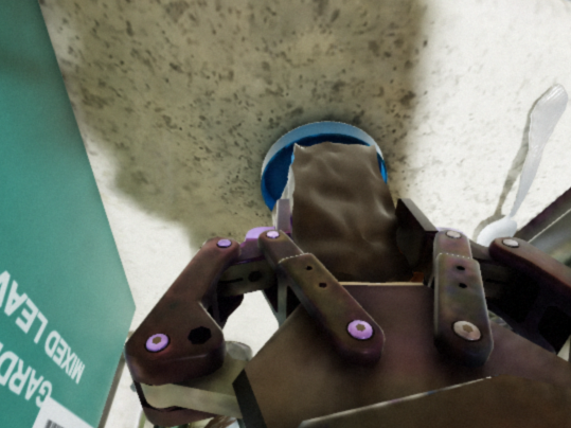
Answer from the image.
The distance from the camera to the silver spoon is 0.211 meters.
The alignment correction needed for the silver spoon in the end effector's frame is 0.140 meters to the right and 0.035 meters up.
